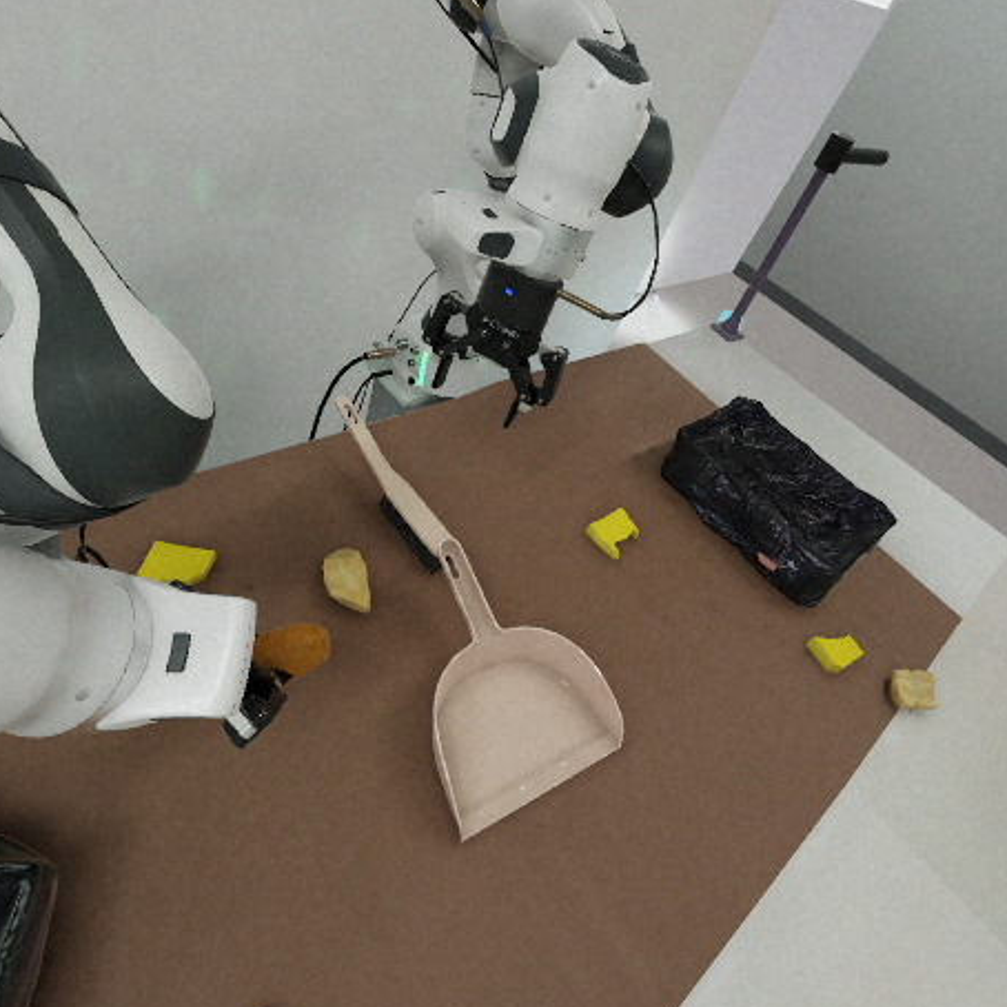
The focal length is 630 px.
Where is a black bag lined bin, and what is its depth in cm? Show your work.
Position in the image: (786, 537)
Endpoints: (692, 421), (853, 567)
Apparent size = sqrt((853 - 692)^2 + (567 - 421)^2) = 217 px
Physical size: about 33.4 cm
Distance = focal length * physical size / apparent size = 630 * 33.4 / 217 = 97.0 cm
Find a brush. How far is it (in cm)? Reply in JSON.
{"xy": [424, 526], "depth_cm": 82.4}
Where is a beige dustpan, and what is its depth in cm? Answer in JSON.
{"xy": [489, 693], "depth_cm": 74.4}
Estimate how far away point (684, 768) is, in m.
0.747
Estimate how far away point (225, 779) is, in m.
0.613
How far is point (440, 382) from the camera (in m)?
0.687
